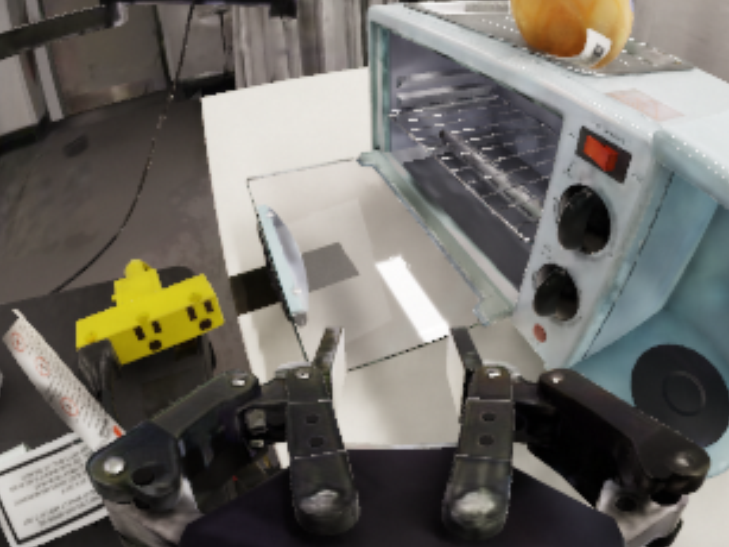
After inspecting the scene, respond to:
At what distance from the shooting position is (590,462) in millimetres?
92

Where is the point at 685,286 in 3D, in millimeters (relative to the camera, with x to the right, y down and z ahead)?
(234, 19, 248)

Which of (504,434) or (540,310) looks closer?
(504,434)

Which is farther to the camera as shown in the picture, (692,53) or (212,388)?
(692,53)

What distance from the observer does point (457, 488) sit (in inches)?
2.70

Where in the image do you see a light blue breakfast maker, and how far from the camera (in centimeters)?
(673, 229), 18.4 centimeters

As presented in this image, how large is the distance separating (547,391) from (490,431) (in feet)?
0.108

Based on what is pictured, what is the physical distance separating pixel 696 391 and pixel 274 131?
0.594m

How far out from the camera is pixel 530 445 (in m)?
0.117

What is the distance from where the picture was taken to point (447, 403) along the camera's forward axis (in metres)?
0.283

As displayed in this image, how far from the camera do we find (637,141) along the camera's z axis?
14.4 cm

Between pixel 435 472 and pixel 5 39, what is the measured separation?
453mm

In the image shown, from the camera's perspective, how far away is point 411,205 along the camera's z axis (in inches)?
14.77

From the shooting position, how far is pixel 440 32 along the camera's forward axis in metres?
0.255

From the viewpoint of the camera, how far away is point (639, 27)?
0.868 meters

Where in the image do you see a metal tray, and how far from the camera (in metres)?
(471, 10), 0.346 metres

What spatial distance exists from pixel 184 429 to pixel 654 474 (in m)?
0.104

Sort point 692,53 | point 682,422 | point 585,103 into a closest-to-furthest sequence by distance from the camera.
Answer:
1. point 585,103
2. point 682,422
3. point 692,53

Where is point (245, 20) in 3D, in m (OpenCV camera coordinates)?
(-0.542, -1.085, 1.555)
